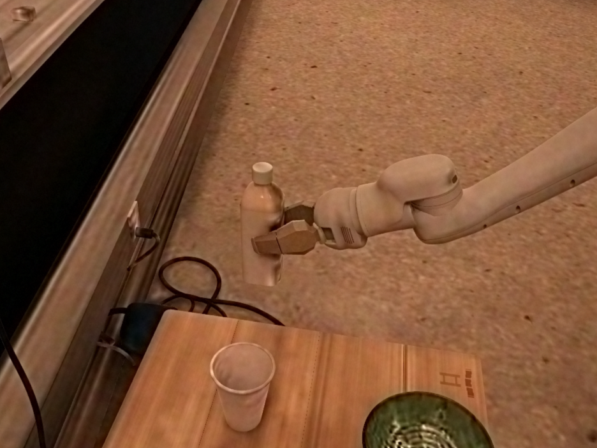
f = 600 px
Input: Under 0.84 metres from the camera, point (134,108)?
A. No
B. Yes
Output: A. No
Input: Distance from camera to the bottle located at (269,270): does it exceed 0.53 metres?
A. No
B. Yes
Output: B. Yes
Input: Is it more than 0.5 metres from the camera to the cup located at (250,371)?
A. Yes
B. No
Output: A. Yes
Input: between point (309,194) and point (361,352) which is further from camera
A. point (361,352)
B. point (309,194)
Output: B. point (309,194)
Input: Under 0.7 metres from the camera, point (21,130)?
A. Yes
B. No
Output: B. No
Input: distance from camera to point (97,312)?
A. 1.96 metres
B. 0.79 metres
C. 1.24 metres
D. 0.50 metres
Output: C. 1.24 metres
Input: How much farther into the scene does point (386,159) lie than point (543,235)?
A. 0.26 metres
B. 0.37 metres
Output: B. 0.37 metres
